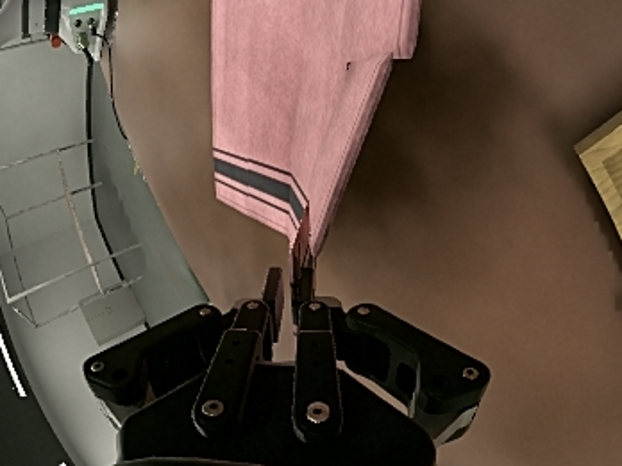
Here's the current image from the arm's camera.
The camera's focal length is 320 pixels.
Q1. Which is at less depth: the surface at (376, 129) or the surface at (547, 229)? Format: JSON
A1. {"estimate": "surface at (547, 229)"}

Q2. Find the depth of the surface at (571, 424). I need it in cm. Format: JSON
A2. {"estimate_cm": 16.0}

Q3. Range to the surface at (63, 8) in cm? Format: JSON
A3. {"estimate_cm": 39.2}

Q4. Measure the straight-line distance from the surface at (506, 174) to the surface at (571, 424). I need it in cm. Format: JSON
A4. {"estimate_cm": 21.0}

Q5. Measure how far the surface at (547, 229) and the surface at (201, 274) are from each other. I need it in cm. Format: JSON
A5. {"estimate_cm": 49.9}

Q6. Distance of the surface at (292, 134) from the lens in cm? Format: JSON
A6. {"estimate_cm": 25.6}

